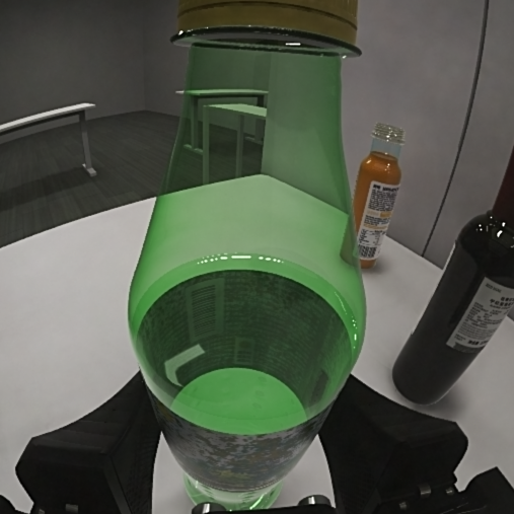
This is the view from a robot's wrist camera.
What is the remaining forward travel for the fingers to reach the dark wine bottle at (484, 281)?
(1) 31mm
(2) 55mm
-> (1)
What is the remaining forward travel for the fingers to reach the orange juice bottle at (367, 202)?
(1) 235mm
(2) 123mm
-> (1)
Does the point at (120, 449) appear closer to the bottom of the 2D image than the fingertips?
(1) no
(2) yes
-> (2)
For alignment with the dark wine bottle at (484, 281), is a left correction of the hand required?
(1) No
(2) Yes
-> (1)
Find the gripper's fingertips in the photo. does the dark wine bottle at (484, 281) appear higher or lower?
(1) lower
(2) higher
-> (2)
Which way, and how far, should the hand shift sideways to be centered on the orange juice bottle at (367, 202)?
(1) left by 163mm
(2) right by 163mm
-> (2)
